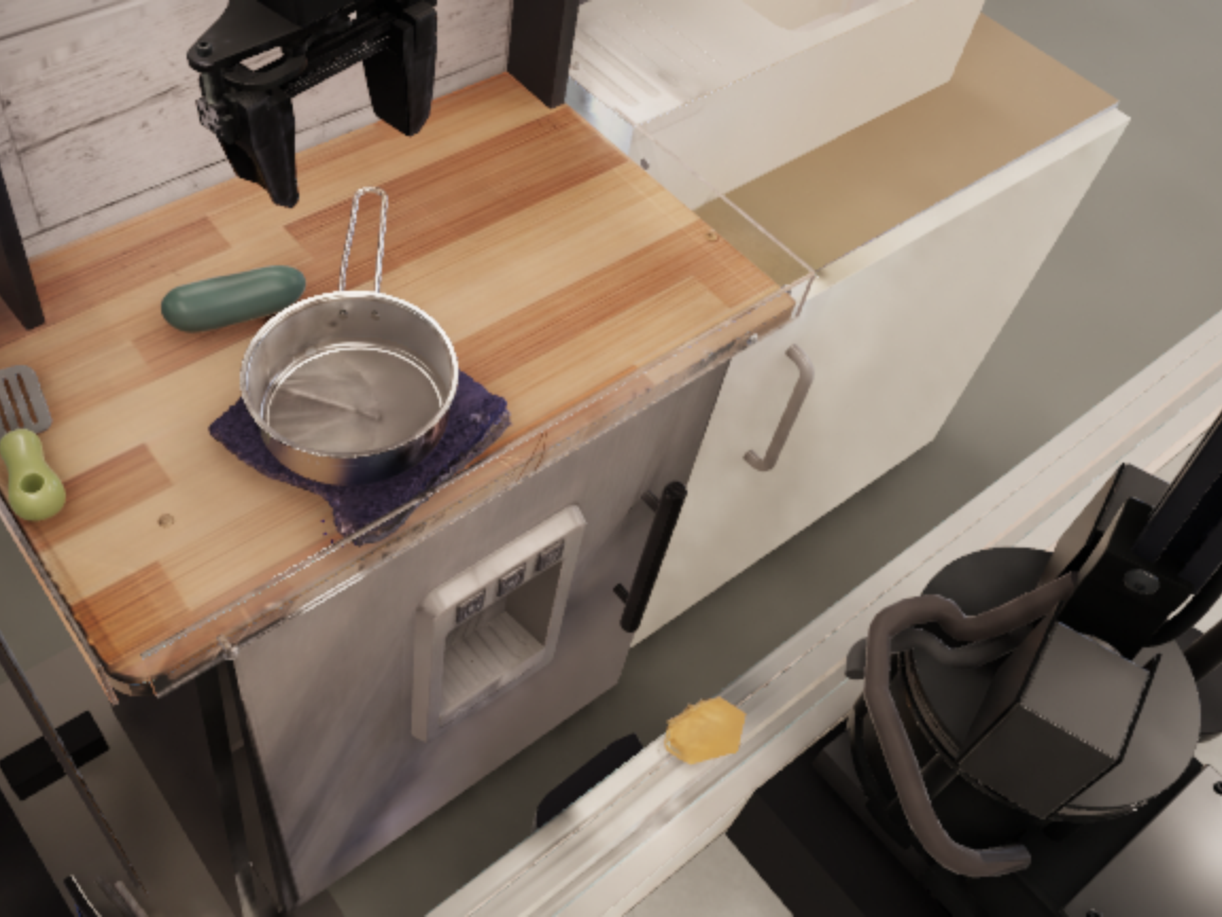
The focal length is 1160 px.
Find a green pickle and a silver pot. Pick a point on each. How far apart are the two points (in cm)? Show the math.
Green pickle: at (251, 285), depth ~ 56.9 cm
Silver pot: at (393, 370), depth ~ 55.3 cm
Offset in the image plane ~ 8.3 cm
Depth offset = 56.9 - 55.3 = 1.6 cm
Distance = sqrt(offset in the image plane**2 + depth offset**2) = sqrt(8.3**2 + 1.6**2) = 8.5 cm
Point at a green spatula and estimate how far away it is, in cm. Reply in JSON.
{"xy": [45, 497], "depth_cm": 49.5}
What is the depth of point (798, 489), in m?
1.027
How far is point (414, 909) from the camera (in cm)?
92.4
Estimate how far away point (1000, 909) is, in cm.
39.9
